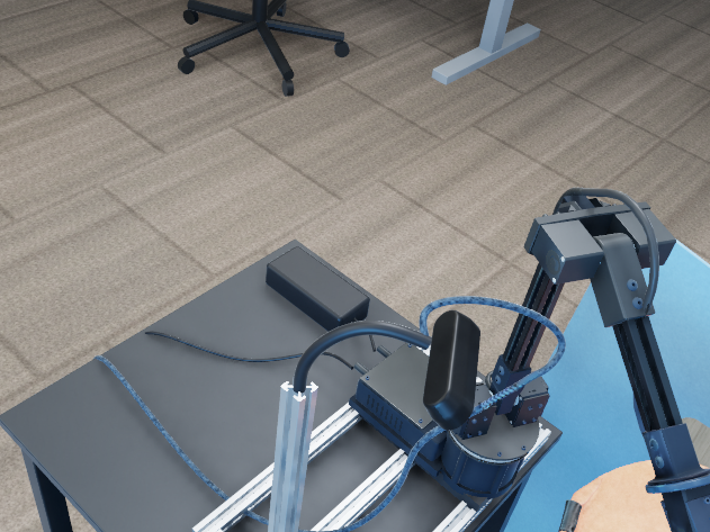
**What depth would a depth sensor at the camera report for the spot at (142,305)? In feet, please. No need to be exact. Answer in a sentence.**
I'd estimate 7 ft.

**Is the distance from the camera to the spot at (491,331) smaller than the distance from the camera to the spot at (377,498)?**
nope

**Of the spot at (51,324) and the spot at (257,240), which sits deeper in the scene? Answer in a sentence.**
The spot at (257,240) is more distant.

